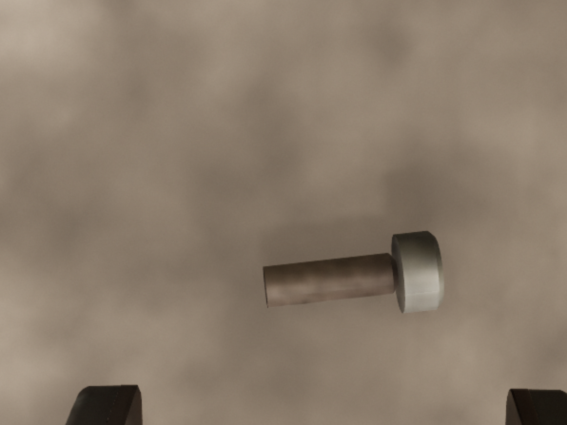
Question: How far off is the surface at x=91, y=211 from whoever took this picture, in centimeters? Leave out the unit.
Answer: 20.8

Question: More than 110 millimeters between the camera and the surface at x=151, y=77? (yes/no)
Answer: Yes

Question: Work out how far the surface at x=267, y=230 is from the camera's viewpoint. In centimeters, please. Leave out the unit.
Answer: 21.1

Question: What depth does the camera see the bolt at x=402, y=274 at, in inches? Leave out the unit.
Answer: 7.9

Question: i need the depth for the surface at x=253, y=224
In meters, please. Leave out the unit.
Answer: 0.211

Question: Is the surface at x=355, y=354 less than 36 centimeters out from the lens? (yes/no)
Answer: Yes

